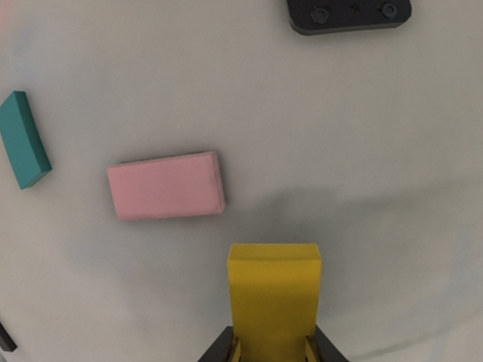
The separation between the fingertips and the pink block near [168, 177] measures 0.093 meters.
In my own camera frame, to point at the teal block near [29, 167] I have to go up.
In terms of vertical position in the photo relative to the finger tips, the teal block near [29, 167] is further up.
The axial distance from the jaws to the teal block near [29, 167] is 0.044 meters.
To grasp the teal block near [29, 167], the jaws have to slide left.
